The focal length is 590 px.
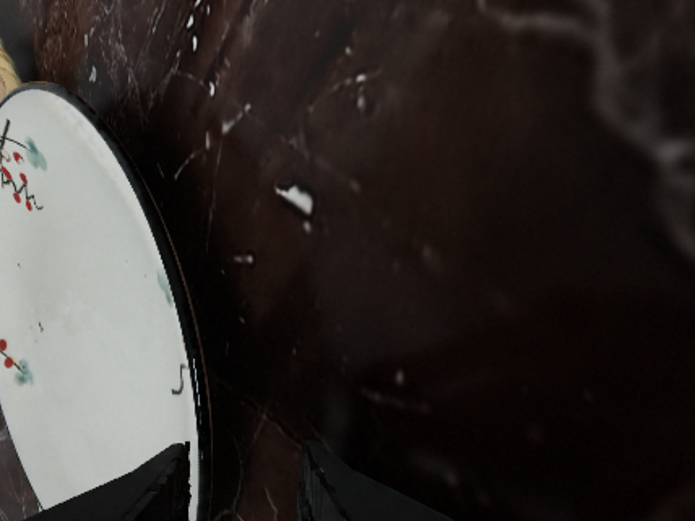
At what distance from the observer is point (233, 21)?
0.152m

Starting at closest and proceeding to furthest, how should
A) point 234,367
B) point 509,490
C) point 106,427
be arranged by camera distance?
point 509,490 → point 234,367 → point 106,427

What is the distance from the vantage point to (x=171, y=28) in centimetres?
17.0

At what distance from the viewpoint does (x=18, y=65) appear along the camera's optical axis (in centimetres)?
25.2

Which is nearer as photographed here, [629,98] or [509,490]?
[629,98]

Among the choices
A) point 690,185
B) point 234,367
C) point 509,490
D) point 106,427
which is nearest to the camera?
point 690,185

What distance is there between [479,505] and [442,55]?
0.295 ft

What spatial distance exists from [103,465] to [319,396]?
0.134 meters

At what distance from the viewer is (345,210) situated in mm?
137

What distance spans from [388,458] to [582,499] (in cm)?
4.3

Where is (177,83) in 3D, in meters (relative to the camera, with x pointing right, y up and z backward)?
(-0.051, 0.053, -0.172)

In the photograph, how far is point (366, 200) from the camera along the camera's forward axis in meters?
0.133

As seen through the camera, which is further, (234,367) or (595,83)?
(234,367)

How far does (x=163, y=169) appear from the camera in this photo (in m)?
0.185

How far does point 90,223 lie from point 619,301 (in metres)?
0.173

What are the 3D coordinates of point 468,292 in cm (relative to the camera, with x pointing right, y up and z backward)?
(2.3, -0.6, -12.0)

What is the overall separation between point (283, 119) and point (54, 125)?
106 mm

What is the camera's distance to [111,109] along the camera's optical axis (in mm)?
201

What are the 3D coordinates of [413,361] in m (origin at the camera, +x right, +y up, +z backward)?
(0.013, -0.022, -0.131)

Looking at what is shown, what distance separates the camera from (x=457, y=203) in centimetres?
11.8

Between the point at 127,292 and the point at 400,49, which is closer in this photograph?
the point at 400,49

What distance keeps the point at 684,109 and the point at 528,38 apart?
2.7 centimetres

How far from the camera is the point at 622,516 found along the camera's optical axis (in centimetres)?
10.7
